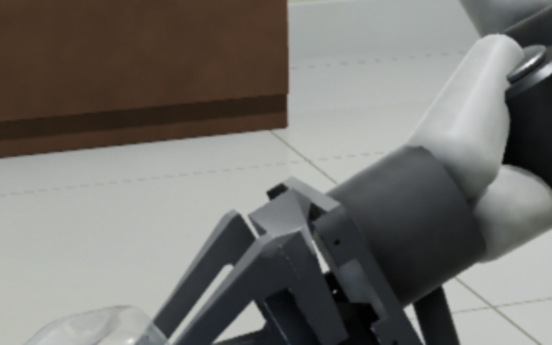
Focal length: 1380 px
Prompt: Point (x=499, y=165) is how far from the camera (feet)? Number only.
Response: 1.8

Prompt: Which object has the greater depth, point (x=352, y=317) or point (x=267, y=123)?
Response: point (x=267, y=123)

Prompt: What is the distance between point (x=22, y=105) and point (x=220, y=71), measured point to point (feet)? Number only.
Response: 1.0

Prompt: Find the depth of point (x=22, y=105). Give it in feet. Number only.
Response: 6.8

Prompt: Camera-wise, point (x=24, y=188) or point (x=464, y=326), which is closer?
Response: point (x=464, y=326)

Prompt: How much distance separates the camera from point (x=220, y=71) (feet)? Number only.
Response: 7.0

